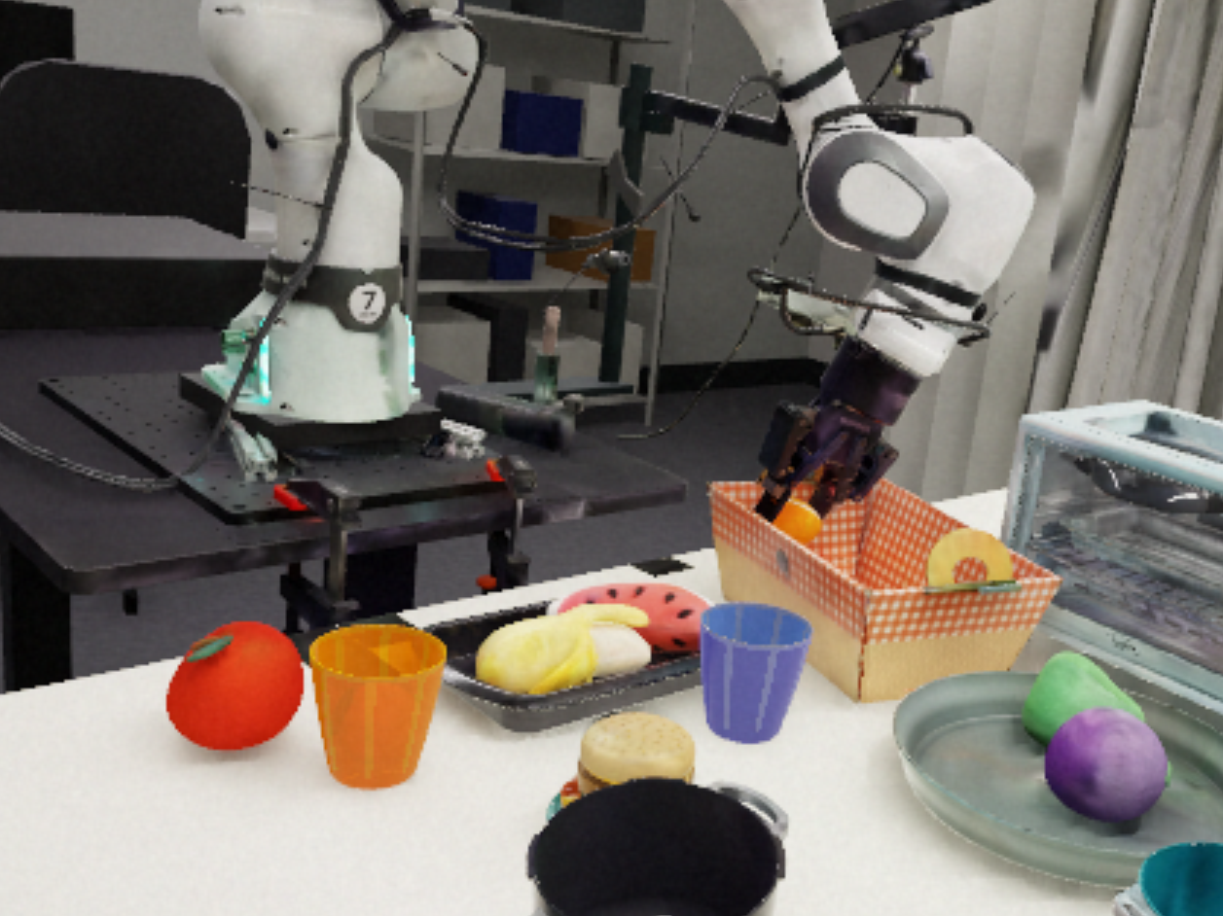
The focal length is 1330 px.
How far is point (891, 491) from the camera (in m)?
1.208
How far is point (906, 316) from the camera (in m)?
1.014
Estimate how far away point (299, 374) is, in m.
1.201
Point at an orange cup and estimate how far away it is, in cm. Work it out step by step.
Pixel: (366, 716)
Edges: (377, 625), (377, 789)
Size in the image = 789 - 625 = 164 px
True size ≈ 10.2 cm
Depth = focal length * true size / size in the image = 1330 * 10.2 / 164 = 82.7 cm
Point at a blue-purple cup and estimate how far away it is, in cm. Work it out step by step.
Pixel: (751, 713)
Edges: (757, 601), (757, 743)
Size in the image = 743 - 601 = 142 px
True size ≈ 10.1 cm
Depth = focal length * true size / size in the image = 1330 * 10.1 / 142 = 94.6 cm
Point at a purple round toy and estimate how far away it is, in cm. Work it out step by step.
Pixel: (1110, 768)
Edges: (1064, 723), (1149, 809)
Size in the image = sqrt((1149 - 1064)^2 + (809 - 723)^2) = 121 px
True size ≈ 7.4 cm
Depth = focal length * true size / size in the image = 1330 * 7.4 / 121 = 81.3 cm
